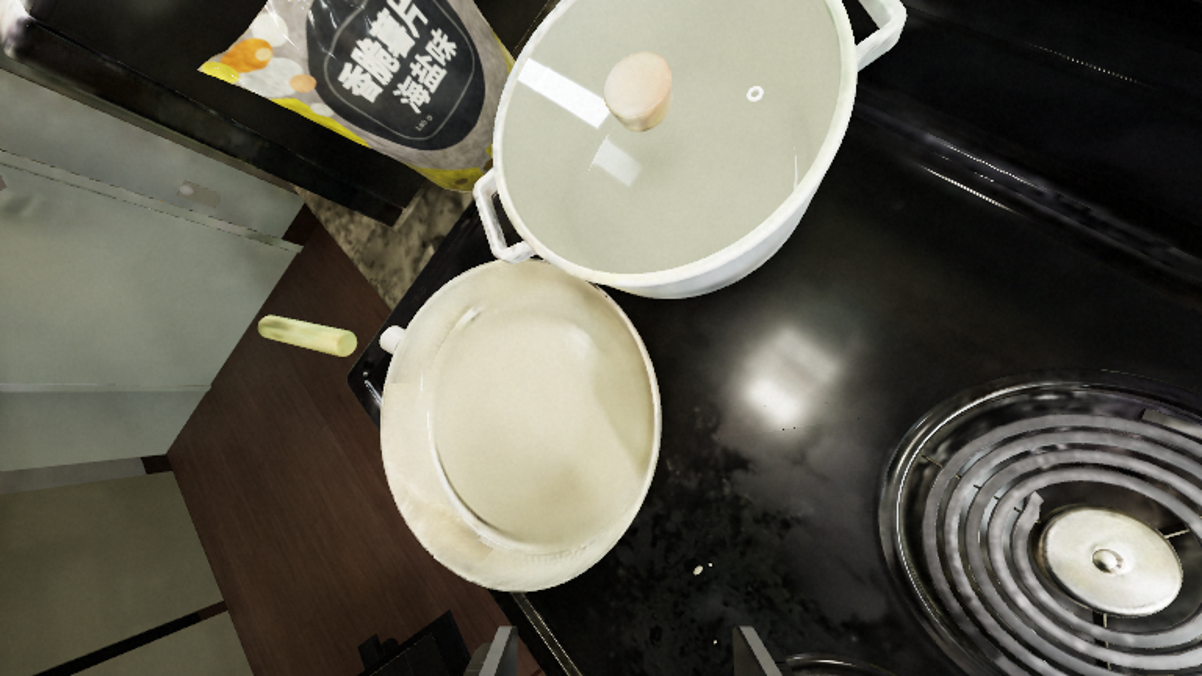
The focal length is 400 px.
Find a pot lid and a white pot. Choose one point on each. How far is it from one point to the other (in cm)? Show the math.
Pot lid: pixel (680, 193), depth ≈ 25.5 cm
White pot: pixel (888, 25), depth ≈ 23.5 cm
Gap in the image plane ≈ 15.0 cm
Depth gap = 25.5 − 23.5 = 2.0 cm
Straight-line distance = √(gap in the image plane² + depth gap²) = √(15.0² + 2.0²) = 15.1 cm
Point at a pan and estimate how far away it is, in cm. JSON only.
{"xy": [573, 395], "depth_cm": 38.2}
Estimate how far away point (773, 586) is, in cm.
31.7
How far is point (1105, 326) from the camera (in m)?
0.266
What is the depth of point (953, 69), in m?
0.267
